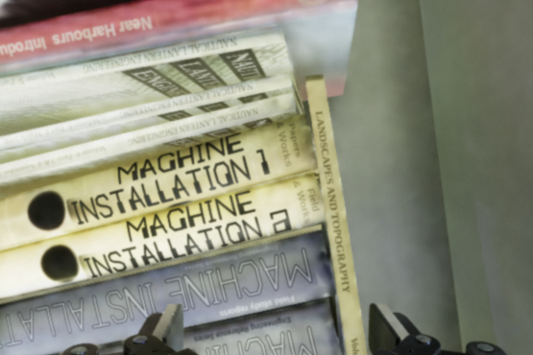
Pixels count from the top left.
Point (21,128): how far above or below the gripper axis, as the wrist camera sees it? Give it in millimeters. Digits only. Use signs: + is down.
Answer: -91
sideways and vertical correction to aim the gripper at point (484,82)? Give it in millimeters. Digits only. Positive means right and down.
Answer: (125, -117)
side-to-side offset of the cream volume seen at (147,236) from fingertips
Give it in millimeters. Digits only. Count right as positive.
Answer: -68
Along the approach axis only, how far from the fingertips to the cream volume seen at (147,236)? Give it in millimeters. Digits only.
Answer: 27
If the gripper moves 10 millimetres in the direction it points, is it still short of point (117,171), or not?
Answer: yes
